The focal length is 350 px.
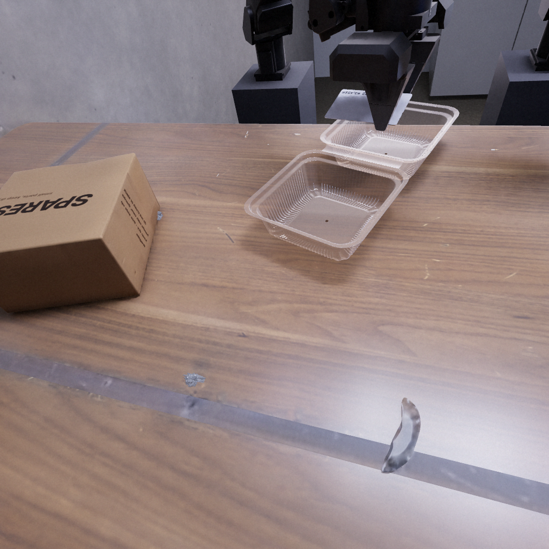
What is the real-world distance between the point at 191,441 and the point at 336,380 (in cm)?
12.2

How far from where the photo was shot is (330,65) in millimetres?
316

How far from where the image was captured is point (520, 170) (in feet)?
1.391

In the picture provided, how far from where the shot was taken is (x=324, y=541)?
0.715 ft

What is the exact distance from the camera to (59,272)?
0.343 meters

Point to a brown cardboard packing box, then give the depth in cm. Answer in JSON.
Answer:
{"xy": [58, 255], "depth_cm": 32.7}

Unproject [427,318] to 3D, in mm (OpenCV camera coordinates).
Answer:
(134, 39, 310)

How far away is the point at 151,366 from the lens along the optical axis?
0.318 meters

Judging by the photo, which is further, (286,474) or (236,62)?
(236,62)

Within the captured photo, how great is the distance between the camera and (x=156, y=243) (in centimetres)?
43.1

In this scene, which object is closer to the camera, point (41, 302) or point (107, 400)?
point (107, 400)

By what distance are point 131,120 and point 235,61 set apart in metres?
0.798

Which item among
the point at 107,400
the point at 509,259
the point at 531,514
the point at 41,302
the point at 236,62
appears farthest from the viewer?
the point at 236,62

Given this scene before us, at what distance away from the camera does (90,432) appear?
28.5 cm

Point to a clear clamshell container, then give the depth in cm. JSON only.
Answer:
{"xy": [350, 201], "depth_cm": 42.9}

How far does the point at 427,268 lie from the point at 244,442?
232 millimetres

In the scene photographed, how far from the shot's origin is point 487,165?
0.440 metres

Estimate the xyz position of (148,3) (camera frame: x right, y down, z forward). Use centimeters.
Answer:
(-38.2, -81.9, 107.0)

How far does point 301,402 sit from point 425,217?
0.817 feet
